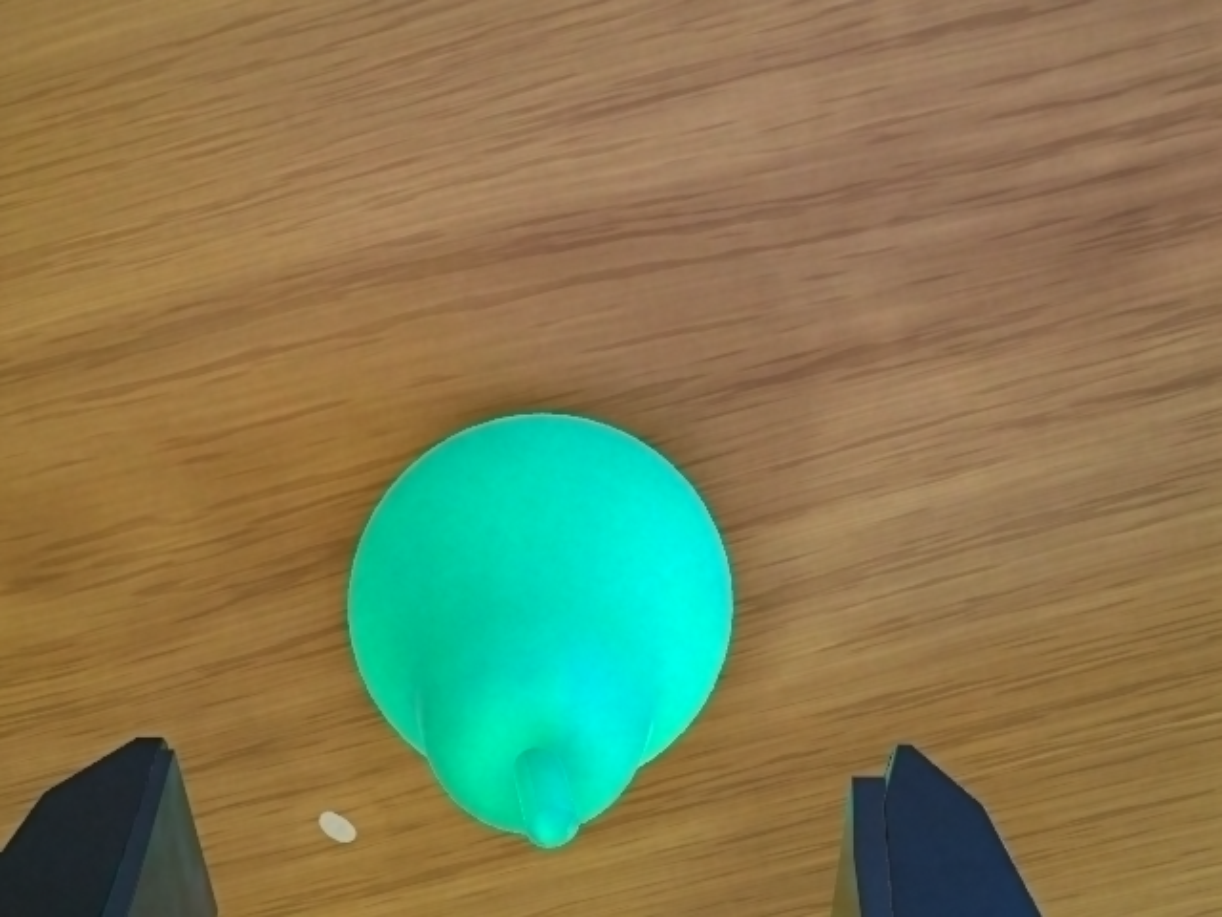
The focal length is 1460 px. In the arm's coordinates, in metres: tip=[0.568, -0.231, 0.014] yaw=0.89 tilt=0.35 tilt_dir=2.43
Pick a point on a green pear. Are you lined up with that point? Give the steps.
Green pear: at (522, 652)
Where the gripper would land: (514, 779)
Gap right in the image ≈ 0.000 m
Gap up in the image ≈ 0.011 m
Image right, in the arm's axes = (cos(yaw), sin(yaw)) = (cos(0.89), sin(0.89)) = (0.629, 0.777)
Image up, in the arm's axes = (-sin(yaw), cos(yaw)) = (-0.777, 0.629)
Move = gap right × image right + gap up × image up = 0.000 × (0.629, 0.777) + 0.011 × (-0.777, 0.629) = (-0.009, 0.007) m
Target = tip + move = (0.568, -0.231) + (-0.009, 0.007) = (0.559, -0.224) m
Length of the move = √((-0.009)² + 0.007²) = 0.011 m
Lined up (within 0.02 m)? 0.011 < 0.02, so yes
